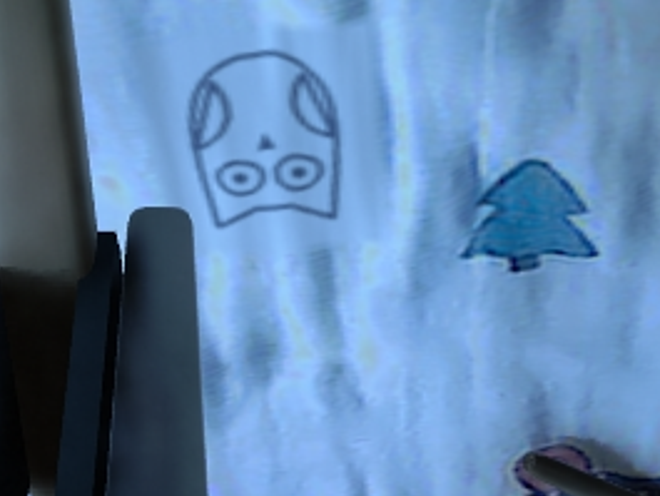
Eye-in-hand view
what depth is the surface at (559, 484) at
7.9 in.
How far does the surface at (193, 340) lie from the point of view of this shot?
3.1 in.
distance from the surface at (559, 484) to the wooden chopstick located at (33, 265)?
5.2 in.
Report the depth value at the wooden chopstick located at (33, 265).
3.2 in.
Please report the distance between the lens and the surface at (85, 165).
3.2 in.
